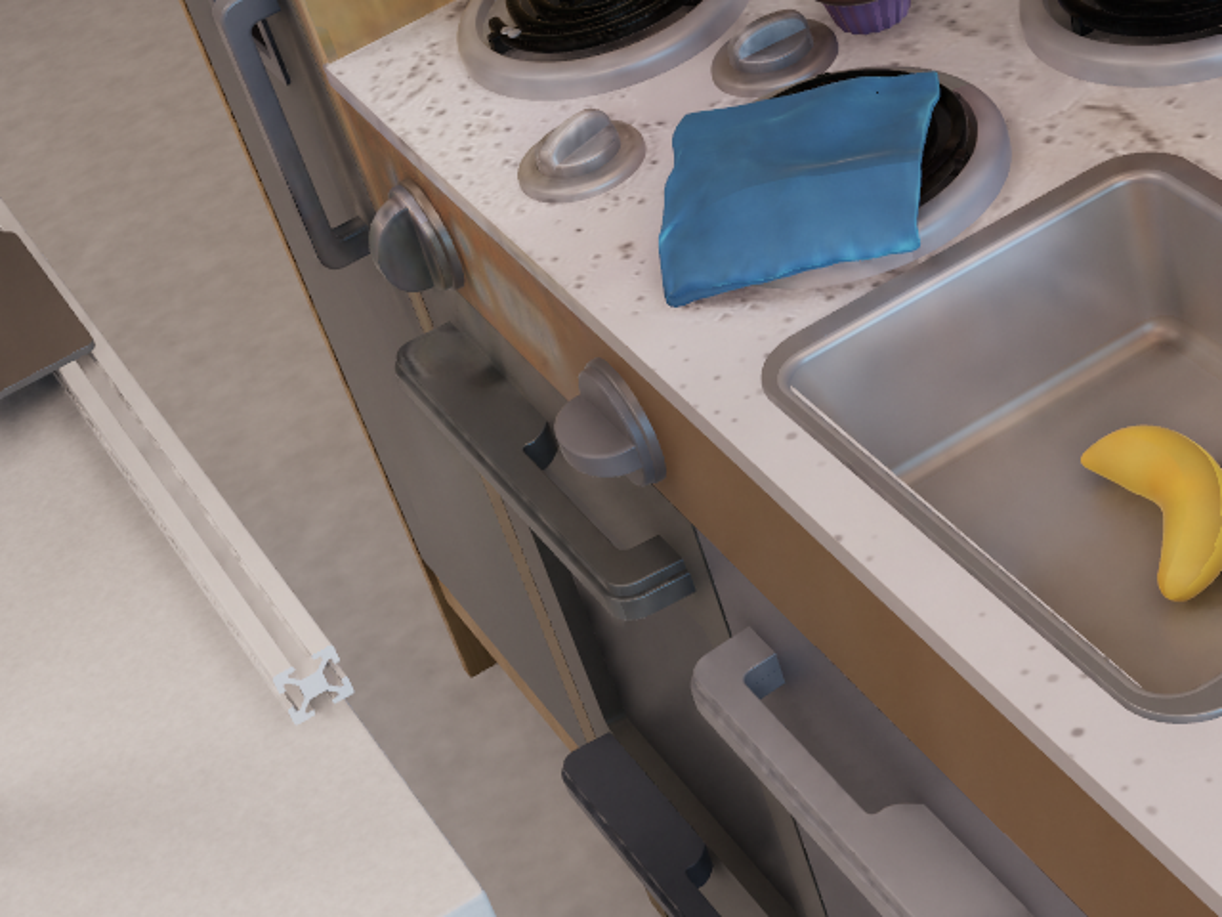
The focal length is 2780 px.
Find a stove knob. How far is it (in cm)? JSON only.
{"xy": [751, 52], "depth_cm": 115.9}
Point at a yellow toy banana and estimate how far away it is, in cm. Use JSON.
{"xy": [1127, 455], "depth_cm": 98.4}
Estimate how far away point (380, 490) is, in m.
2.056
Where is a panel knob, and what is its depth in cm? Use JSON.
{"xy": [421, 266], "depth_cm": 126.2}
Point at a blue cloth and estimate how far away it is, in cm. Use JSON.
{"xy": [737, 197], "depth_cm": 104.6}
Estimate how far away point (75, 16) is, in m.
2.826
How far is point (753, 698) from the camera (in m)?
1.069
